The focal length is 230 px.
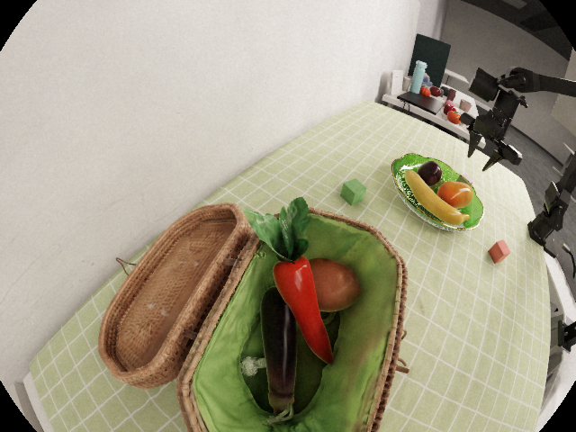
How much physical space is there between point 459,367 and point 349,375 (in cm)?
20.6

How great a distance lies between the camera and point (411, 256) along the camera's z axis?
35.2 centimetres

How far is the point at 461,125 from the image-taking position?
2.901 feet

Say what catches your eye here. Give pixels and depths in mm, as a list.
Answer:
- yellow banana (454, 213): 369 mm
- dark purple mangosteen (432, 177): 431 mm
- red carrot (276, 236): 227 mm
- laptop (427, 105): 960 mm
- orange yellow mango (463, 192): 386 mm
- green block (350, 190): 409 mm

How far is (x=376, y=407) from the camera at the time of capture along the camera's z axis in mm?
120

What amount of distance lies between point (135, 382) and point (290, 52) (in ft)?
2.006

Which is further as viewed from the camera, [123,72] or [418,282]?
[418,282]

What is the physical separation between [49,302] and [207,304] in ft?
1.029

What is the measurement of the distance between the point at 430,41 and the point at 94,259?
2374 millimetres

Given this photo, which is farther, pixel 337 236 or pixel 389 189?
pixel 389 189

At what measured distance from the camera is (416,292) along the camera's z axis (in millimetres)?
306

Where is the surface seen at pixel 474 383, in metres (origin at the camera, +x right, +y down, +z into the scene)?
(0.281, 0.252, 0.193)

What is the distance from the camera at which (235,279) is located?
7.31 inches

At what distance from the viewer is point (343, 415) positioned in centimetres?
14.7

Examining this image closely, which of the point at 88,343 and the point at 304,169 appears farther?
the point at 304,169

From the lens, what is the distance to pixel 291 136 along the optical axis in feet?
1.985

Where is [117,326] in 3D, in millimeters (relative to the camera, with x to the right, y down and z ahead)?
(-241, 156, 233)

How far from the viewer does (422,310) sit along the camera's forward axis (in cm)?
28.6
